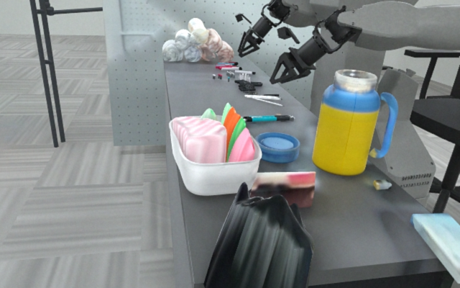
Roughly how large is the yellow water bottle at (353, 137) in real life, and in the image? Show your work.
Actual size ≈ 19.6 cm
Opposite edges: (347, 176), (365, 72)
Apparent size = √((365 − 347)² + (176 − 72)²) = 106 px
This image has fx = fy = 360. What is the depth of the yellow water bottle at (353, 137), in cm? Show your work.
Depth = focal length × actual size ÷ apparent size = 360 × 19.6 ÷ 106 = 66.6 cm
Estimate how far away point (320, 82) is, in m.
1.315
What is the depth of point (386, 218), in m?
0.555
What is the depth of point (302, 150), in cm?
77.0
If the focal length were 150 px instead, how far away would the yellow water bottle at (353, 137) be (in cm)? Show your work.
Depth = focal length × actual size ÷ apparent size = 150 × 19.6 ÷ 106 = 27.7 cm
